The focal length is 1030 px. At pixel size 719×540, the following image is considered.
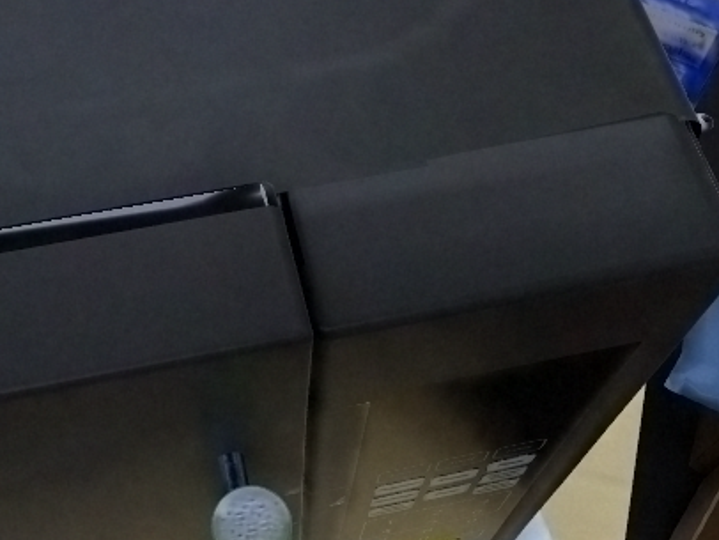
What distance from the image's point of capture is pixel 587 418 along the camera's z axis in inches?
10.16

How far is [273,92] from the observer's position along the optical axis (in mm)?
199

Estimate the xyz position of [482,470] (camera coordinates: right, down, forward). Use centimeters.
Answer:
(3.3, 5.3, 27.7)

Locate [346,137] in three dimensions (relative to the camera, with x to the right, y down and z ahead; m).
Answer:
(-0.003, -0.025, 0.195)

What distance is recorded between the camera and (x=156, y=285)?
0.568 ft

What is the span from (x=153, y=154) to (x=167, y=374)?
1.73 inches

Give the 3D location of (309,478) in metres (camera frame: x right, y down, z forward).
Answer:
(-0.012, 0.051, 0.249)

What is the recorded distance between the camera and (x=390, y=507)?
288 millimetres

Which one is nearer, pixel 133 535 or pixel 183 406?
pixel 183 406

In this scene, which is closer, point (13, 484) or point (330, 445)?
point (13, 484)

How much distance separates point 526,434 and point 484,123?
0.301 feet

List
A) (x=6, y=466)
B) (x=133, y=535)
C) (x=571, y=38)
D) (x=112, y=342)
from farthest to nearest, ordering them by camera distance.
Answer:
1. (x=133, y=535)
2. (x=571, y=38)
3. (x=6, y=466)
4. (x=112, y=342)

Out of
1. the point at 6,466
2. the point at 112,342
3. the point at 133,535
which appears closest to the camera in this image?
the point at 112,342

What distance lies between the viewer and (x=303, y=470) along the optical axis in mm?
240

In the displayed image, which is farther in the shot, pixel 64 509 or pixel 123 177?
pixel 64 509

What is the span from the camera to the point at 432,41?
207mm

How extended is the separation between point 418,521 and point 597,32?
16.2 centimetres

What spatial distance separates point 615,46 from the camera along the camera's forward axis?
0.688 feet

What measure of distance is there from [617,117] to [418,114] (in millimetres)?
38

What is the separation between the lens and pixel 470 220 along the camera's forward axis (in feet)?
0.617

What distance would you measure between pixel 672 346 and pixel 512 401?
36mm

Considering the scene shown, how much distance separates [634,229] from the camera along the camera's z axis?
0.620ft

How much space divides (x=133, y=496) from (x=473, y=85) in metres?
0.114
